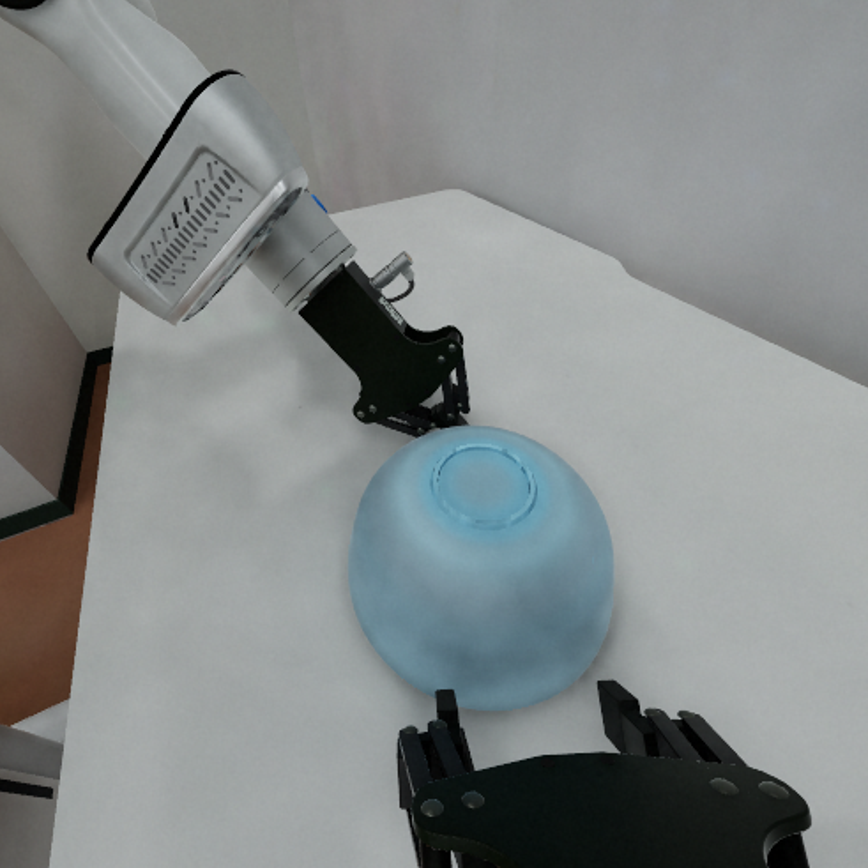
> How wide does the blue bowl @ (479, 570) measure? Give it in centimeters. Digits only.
12.7
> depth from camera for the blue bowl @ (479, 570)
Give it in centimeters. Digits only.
17.1
